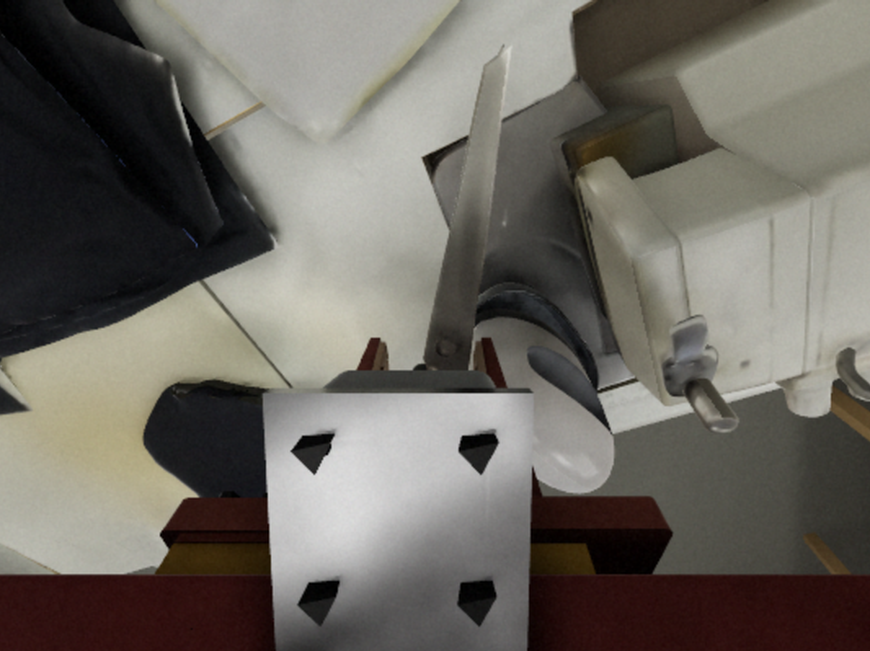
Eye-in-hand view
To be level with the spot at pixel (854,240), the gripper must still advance 2.3 centimetres.
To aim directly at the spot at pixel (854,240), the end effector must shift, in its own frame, up.
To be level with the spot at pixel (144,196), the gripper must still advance 8.8 centimetres.
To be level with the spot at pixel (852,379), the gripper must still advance 1.1 centimetres.
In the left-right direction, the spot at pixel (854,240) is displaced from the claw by 15.4 centimetres right.
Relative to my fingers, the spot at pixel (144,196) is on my left.
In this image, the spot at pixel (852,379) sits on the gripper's right.
